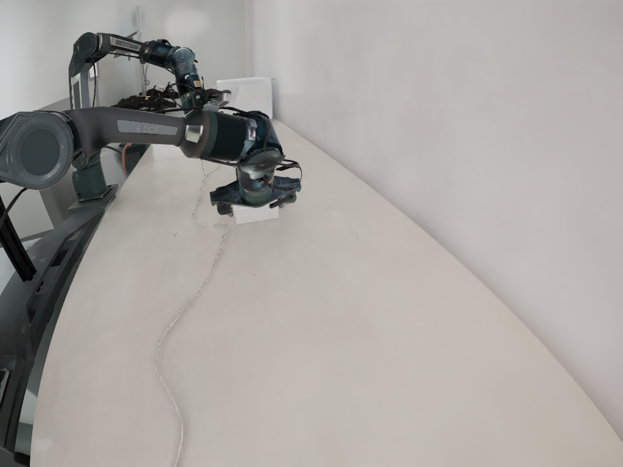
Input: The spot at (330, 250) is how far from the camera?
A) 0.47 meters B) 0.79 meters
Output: A
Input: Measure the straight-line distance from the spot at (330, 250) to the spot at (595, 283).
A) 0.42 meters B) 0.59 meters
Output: A
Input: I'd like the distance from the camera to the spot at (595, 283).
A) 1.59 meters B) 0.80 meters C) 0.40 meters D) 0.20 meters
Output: D
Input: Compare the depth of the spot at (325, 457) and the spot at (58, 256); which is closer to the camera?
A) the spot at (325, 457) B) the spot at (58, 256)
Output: A
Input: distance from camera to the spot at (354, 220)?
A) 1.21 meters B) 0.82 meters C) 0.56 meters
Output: C
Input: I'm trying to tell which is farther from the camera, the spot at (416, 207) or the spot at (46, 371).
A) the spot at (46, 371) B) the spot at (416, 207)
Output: B
